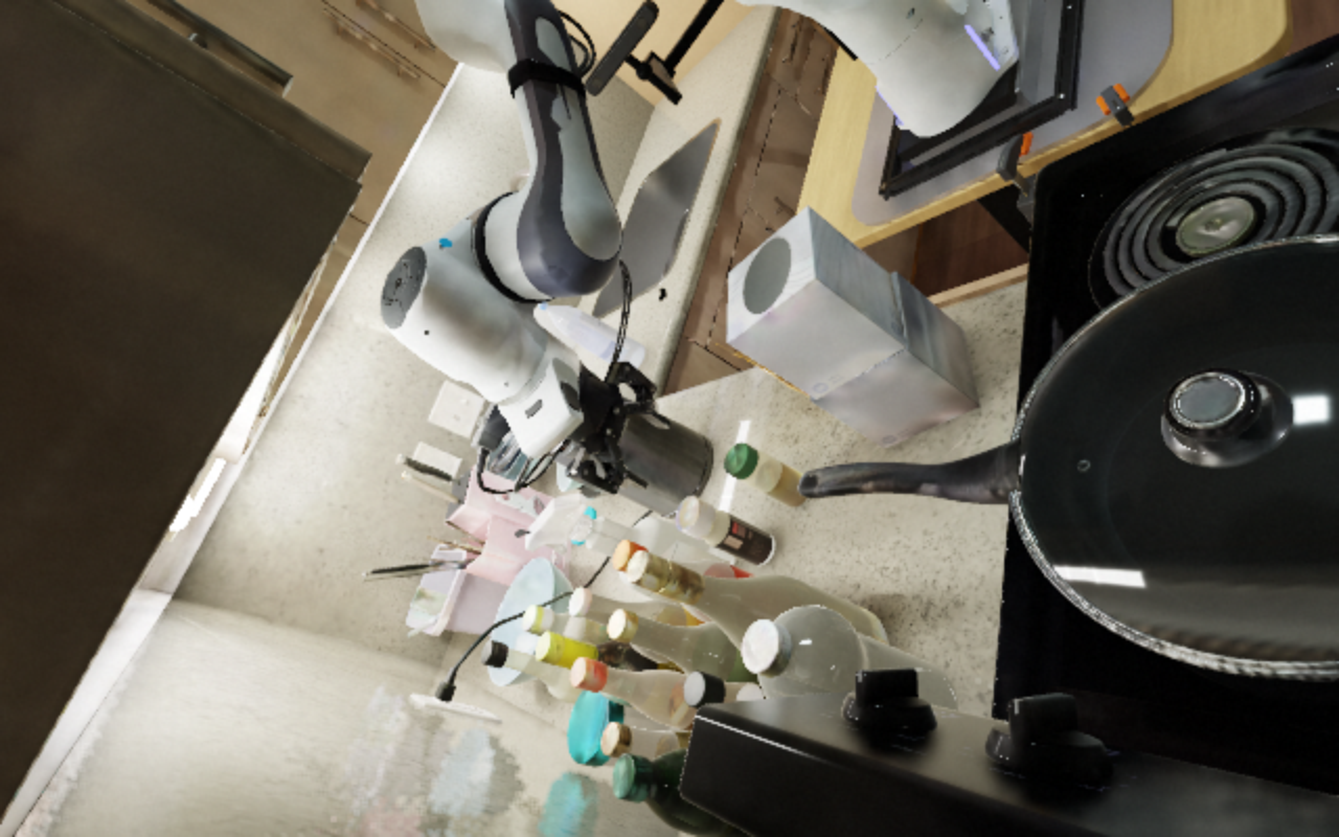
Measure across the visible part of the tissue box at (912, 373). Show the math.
Physical size ≈ 15.8 cm
Endpoints: (869, 439), (949, 318)
Size in the image = √((949 − 869)² + (439 − 318)²) = 145 px
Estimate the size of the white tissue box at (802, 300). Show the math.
Physical size ≈ 16.3 cm
Endpoints: (757, 248), (863, 372)
Size in the image = √((863 − 757)² + (372 − 248)²) = 163 px
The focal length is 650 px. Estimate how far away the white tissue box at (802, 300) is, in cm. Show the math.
Depth = focal length × physical size / size in the image = 650 × 16.3 / 163 = 65.0 cm
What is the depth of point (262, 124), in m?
0.272
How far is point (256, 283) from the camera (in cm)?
25.9
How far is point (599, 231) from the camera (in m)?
0.532
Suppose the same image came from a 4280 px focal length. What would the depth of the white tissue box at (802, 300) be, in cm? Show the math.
Depth = focal length × physical size / size in the image = 4280 × 16.3 / 163 = 428.0 cm
